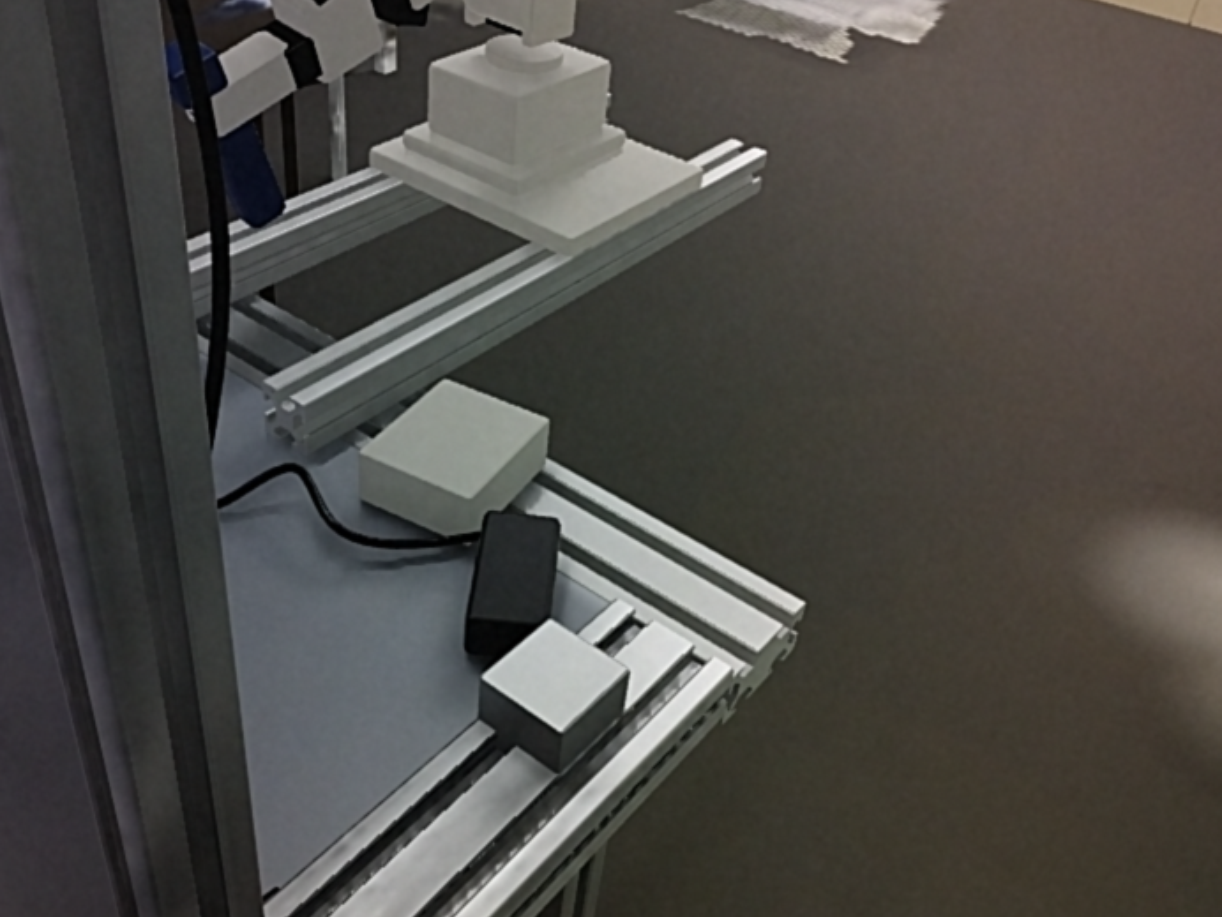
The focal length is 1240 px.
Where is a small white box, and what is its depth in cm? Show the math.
Location: (438, 483)
Edge pixels: (384, 429), (522, 488)
Size in the image = √((522 - 384)² + (488 - 429)²) = 150 px
Real size ≈ 6.9 cm
Distance = focal length · real size / size in the image = 1240 · 6.9 / 150 = 57.0 cm
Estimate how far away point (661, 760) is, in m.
0.489
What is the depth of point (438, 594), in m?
0.526
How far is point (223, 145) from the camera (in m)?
0.610
